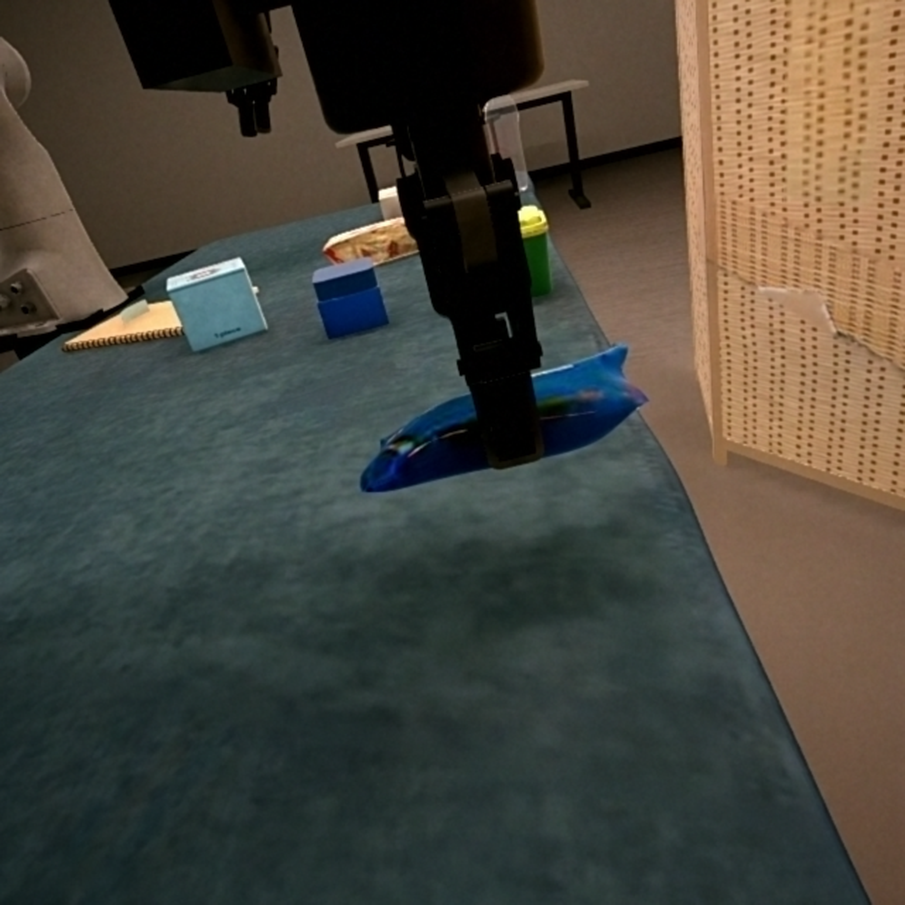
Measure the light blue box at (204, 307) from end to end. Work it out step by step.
Real span: about 8.2 cm
Edge pixels: (178, 317), (254, 291)
Span in pixels = sqrt((254 - 178)^2 + (317 - 291)^2) = 80 px
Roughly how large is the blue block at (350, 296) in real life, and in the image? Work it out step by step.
Real span: about 6.0 cm
Edge pixels: (318, 305), (380, 289)
Span in pixels = sqrt((380 - 318)^2 + (305 - 289)^2) = 64 px
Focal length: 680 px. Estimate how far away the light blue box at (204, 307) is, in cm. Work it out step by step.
Depth = focal length * real span / span in pixels = 680 * 8.2 / 80 = 69.7 cm
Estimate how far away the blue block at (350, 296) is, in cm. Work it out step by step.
Depth = focal length * real span / span in pixels = 680 * 6.0 / 64 = 63.8 cm
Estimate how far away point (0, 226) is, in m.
0.94
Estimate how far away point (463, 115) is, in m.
0.20
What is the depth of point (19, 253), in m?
0.95
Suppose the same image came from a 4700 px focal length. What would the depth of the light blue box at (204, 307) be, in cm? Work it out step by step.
Depth = focal length * real span / span in pixels = 4700 * 8.2 / 80 = 481.8 cm
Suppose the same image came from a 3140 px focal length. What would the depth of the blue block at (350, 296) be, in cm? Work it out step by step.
Depth = focal length * real span / span in pixels = 3140 * 6.0 / 64 = 294.4 cm
